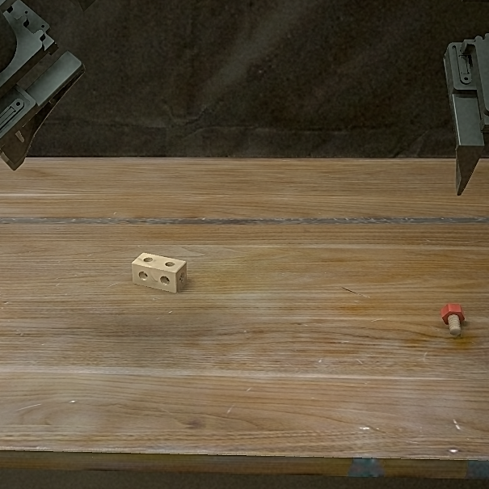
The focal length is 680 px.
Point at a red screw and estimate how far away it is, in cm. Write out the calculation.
Position in the image: (457, 313)
Opposite edges: (447, 304), (461, 332)
Apparent span = sqrt((461 - 447)**2 + (332 - 304)**2) = 31 px
Physical span ~ 3.6 cm
Depth = focal length * physical span / apparent span = 680 * 3.6 / 31 = 79.0 cm
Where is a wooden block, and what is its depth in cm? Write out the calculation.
Position in the image: (148, 264)
Opposite edges: (131, 266), (186, 278)
Apparent span = sqrt((186 - 131)**2 + (278 - 266)**2) = 56 px
Physical span ~ 6.8 cm
Depth = focal length * physical span / apparent span = 680 * 6.8 / 56 = 82.6 cm
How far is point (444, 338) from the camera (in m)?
0.745
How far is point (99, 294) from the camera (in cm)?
82.7
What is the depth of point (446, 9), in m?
1.120
